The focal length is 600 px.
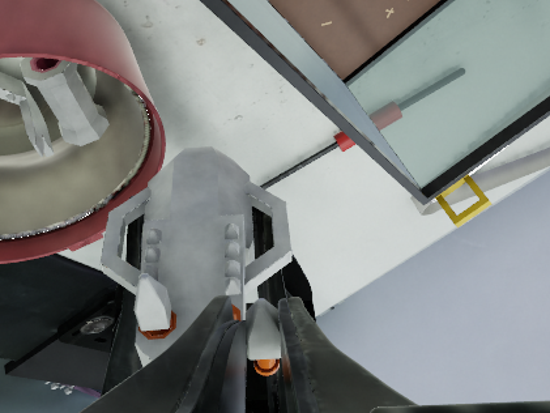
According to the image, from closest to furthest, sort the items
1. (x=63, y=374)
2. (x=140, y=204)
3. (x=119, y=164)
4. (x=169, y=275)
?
1. (x=169, y=275)
2. (x=140, y=204)
3. (x=119, y=164)
4. (x=63, y=374)

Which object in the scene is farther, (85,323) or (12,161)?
(85,323)

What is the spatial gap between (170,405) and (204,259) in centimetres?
11.9

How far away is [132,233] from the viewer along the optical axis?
0.790 ft

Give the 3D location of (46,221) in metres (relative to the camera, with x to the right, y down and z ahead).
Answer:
(-0.134, 0.009, 0.351)

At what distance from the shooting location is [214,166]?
9.20 inches

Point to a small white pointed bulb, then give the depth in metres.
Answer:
(146, 315), 0.178 metres

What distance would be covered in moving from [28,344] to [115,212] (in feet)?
1.225

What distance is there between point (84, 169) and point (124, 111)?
1.88 inches

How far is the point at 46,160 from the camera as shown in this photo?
1.213ft

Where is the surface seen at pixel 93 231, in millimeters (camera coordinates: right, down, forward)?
(-106, 15, 350)

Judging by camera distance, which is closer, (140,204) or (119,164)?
(140,204)

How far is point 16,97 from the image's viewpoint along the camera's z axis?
31.0 cm

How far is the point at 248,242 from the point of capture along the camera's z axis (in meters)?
0.223

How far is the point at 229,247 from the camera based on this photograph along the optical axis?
0.201 m

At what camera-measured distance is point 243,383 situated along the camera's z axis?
13.9cm

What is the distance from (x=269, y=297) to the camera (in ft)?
0.805
